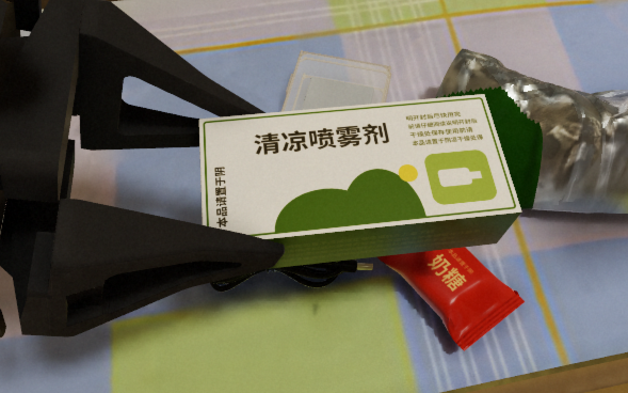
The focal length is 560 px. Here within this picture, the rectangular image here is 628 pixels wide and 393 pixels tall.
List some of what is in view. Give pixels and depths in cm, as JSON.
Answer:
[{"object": "green white spray carton", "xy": [288, 164], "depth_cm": 20.8}, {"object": "red candy packet", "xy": [468, 291], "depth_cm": 27.1}]

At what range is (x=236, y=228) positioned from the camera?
196mm

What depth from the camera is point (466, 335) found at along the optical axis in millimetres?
268

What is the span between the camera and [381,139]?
0.214 meters

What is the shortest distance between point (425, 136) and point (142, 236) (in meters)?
0.112

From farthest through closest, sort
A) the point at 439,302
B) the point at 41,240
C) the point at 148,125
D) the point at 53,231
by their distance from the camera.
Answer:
the point at 439,302
the point at 148,125
the point at 53,231
the point at 41,240

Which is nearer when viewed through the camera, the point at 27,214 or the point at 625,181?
the point at 27,214

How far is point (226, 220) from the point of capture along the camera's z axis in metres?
0.197

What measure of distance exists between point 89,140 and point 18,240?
2.03 inches

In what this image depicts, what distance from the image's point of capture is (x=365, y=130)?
0.216m

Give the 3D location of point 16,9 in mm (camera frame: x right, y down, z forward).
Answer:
(-100, -63, 188)

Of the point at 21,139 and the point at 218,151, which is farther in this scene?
the point at 218,151

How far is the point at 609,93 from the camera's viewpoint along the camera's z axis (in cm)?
32.3

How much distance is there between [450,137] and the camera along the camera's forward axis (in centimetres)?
21.5

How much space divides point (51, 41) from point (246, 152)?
0.074 metres

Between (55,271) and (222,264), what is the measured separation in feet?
0.212

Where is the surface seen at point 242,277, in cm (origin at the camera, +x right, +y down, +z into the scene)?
(-3.7, 4.1, 28.8)

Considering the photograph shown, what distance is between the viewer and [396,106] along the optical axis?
0.725 ft
